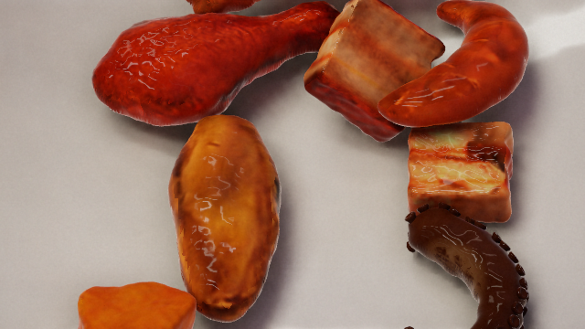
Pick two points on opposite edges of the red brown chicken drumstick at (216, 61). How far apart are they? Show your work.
Real size ≈ 3.1 cm
Endpoints: (212, 12), (222, 112)
Size in the image = √((222 - 212)² + (112 - 12)²) = 100 px
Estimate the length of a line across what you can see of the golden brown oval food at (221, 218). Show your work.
Real size ≈ 3.2 cm
Endpoints: (171, 218), (278, 218)
Size in the image = 278 - 171 = 107 px
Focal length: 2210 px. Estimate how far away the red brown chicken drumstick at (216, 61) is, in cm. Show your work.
Distance from the camera = focal length · real size / size in the image = 2210 · 3.1 / 100 = 68.5 cm
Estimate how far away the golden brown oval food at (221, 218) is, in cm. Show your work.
Distance from the camera = focal length · real size / size in the image = 2210 · 3.2 / 107 = 66.1 cm
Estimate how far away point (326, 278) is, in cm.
65.4
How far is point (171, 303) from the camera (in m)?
0.624
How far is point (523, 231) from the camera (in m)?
0.656
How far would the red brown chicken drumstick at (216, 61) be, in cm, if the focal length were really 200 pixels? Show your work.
Distance from the camera = focal length · real size / size in the image = 200 · 3.1 / 100 = 6.2 cm
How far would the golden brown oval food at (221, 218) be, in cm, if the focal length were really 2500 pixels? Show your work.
Distance from the camera = focal length · real size / size in the image = 2500 · 3.2 / 107 = 74.8 cm
